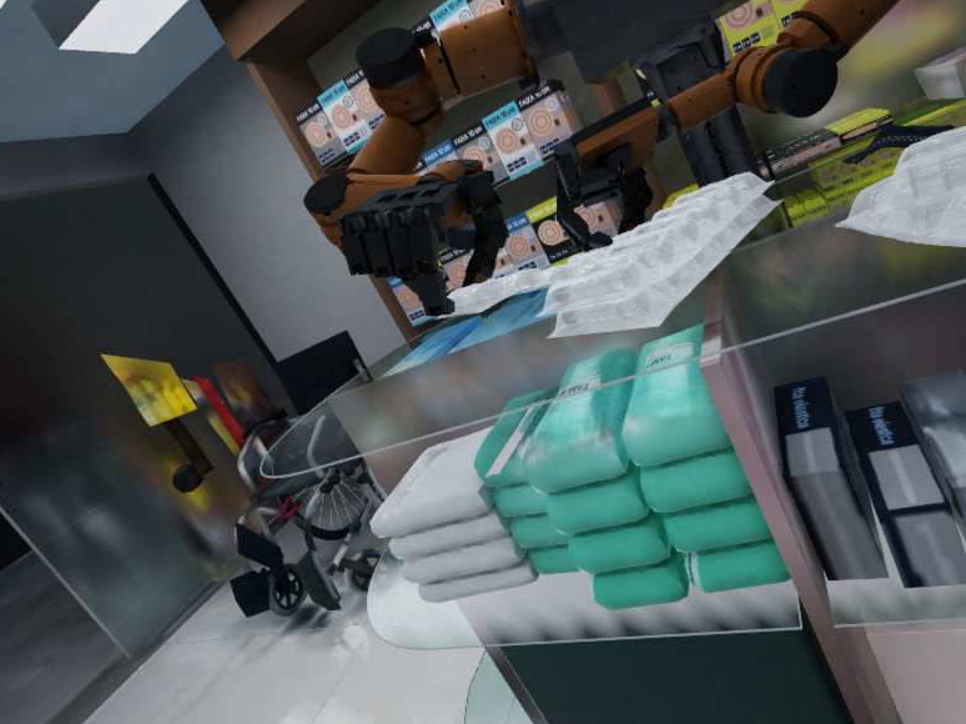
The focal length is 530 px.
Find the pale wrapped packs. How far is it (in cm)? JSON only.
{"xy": [466, 524], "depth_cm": 56.8}
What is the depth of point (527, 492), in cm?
53.7
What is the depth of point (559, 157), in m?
0.709
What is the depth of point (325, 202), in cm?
93.9
